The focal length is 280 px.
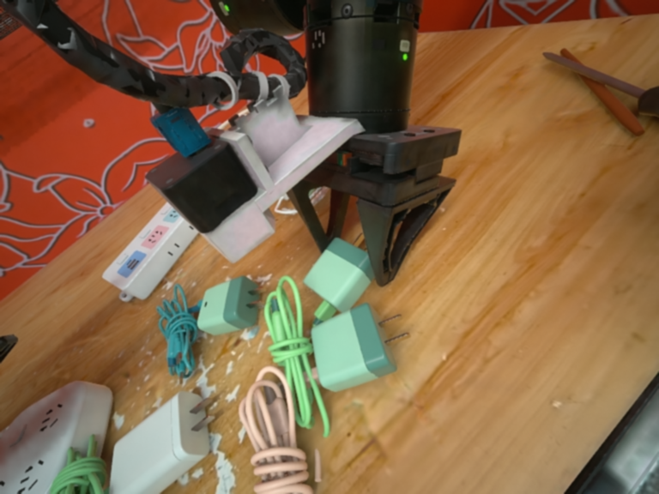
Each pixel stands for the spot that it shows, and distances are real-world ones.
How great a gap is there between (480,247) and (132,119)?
2.177 feet

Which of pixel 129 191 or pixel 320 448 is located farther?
pixel 129 191

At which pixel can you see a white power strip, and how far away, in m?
(152, 249), 0.340 m

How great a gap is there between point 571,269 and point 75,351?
19.67 inches

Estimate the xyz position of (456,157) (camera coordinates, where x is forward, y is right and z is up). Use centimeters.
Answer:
(26.2, 12.0, 8.5)

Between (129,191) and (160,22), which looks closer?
(160,22)

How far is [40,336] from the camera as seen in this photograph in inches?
15.40

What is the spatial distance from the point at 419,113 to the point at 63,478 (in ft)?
1.462

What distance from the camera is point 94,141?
534mm

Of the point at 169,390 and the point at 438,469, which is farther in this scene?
the point at 169,390

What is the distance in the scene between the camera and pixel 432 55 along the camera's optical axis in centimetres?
39.9

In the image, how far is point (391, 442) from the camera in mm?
155

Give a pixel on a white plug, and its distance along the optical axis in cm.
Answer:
(172, 426), 18.6 cm

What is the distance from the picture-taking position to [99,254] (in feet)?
1.555

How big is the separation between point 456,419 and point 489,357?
0.040 m

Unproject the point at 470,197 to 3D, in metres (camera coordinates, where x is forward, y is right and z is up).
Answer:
(0.228, 0.117, 0.041)

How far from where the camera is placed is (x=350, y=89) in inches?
5.23

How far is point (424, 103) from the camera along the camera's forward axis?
337mm

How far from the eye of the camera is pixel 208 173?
10.4 centimetres
